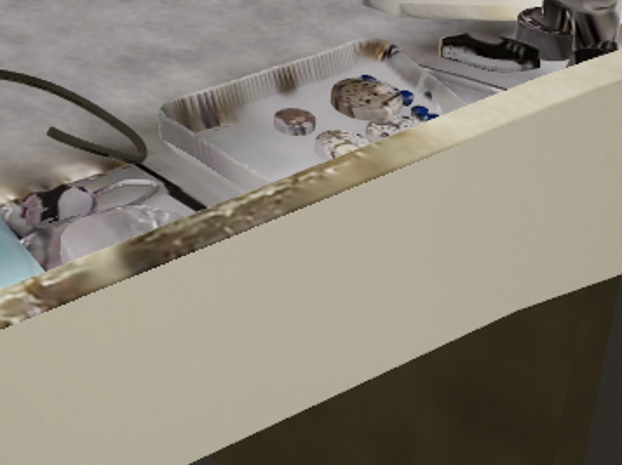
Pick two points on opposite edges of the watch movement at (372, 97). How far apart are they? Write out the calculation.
Physical size ≈ 4.0 cm
Edges: (331, 97), (414, 97)
Apparent size = 414 - 331 = 83 px
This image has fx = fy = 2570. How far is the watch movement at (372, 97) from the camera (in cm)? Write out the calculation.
Distance from the camera = focal length * physical size / apparent size = 2570 * 4.0 / 83 = 123.9 cm
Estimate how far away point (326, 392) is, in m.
1.022
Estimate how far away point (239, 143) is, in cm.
114.7
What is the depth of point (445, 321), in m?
1.054
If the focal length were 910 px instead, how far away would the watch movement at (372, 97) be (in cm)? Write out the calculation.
Distance from the camera = focal length * physical size / apparent size = 910 * 4.0 / 83 = 43.9 cm
